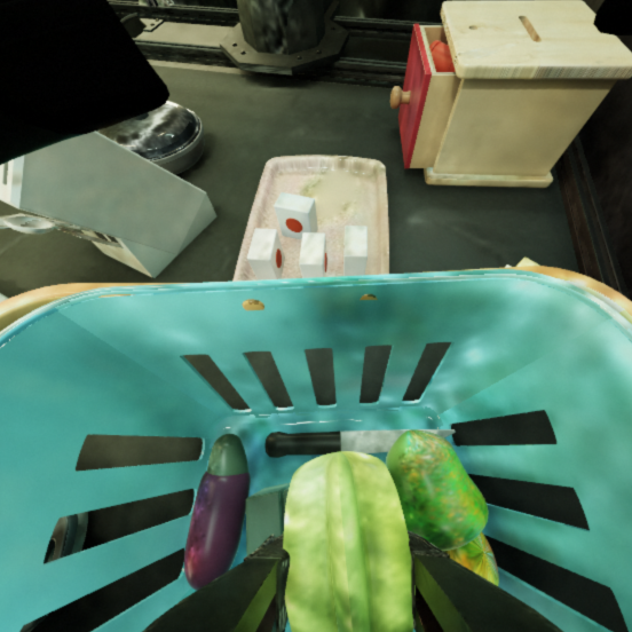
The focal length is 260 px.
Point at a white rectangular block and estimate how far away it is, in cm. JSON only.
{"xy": [294, 210], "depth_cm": 24.0}
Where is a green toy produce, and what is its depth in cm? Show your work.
Pixel: (329, 497)
Opposite edges: (286, 586), (410, 581)
Span in pixels = √((410 − 286)² + (586 − 581)²) = 124 px
Real span ≈ 4.3 cm
Distance = focal length × real span / span in pixels = 260 × 4.3 / 124 = 9.0 cm
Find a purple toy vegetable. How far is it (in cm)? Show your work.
Pixel: (206, 537)
Opposite edges: (193, 508), (244, 518)
Span in pixels = √((244 − 193)² + (518 − 508)²) = 52 px
Real span ≈ 3.1 cm
Distance = focal length × real span / span in pixels = 260 × 3.1 / 52 = 15.5 cm
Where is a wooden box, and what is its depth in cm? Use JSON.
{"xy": [468, 126], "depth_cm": 26.1}
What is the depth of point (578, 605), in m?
0.155
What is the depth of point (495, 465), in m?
0.145
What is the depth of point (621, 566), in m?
0.091
